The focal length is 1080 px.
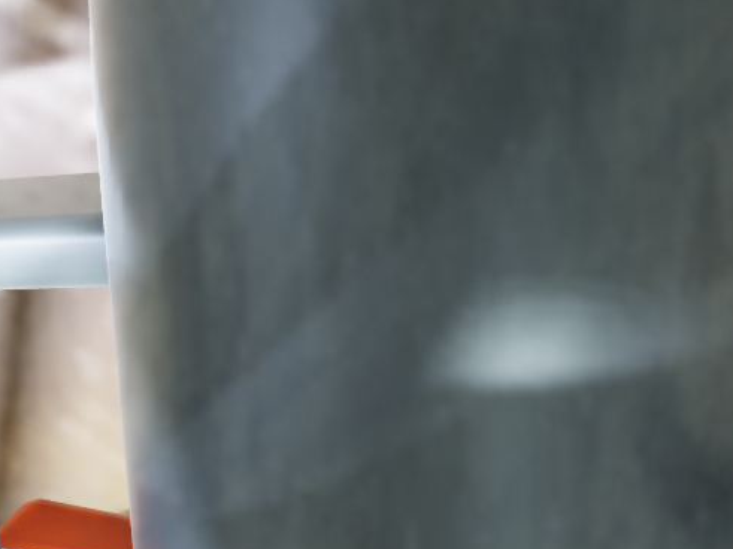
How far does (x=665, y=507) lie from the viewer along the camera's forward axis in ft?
0.264

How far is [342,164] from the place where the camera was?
0.229 ft

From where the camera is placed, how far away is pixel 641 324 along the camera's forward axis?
0.240 ft

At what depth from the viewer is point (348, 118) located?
69 millimetres

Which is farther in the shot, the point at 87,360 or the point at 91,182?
the point at 87,360

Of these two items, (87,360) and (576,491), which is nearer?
(576,491)

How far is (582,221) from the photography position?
6.9cm

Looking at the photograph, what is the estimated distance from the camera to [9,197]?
0.120m

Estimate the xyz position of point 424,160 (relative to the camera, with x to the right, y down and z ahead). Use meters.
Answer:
(0.004, -0.007, 0.068)

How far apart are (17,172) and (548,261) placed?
103mm

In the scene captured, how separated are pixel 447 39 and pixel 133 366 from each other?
42 millimetres

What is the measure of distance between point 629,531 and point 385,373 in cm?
2.3

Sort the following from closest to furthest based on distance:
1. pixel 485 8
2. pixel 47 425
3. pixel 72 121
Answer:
pixel 485 8
pixel 72 121
pixel 47 425

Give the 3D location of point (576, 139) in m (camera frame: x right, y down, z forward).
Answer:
(0.013, -0.008, 0.067)

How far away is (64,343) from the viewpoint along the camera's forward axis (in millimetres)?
163

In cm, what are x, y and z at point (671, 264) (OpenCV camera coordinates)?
(2.1, -0.1, 7.2)

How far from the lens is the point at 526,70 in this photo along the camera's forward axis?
0.216 ft

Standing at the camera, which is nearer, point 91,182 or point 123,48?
point 123,48

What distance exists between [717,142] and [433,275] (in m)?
0.020

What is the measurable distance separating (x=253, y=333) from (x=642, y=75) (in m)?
0.032

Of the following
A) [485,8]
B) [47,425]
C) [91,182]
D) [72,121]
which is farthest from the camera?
[47,425]

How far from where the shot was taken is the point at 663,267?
7.2 cm
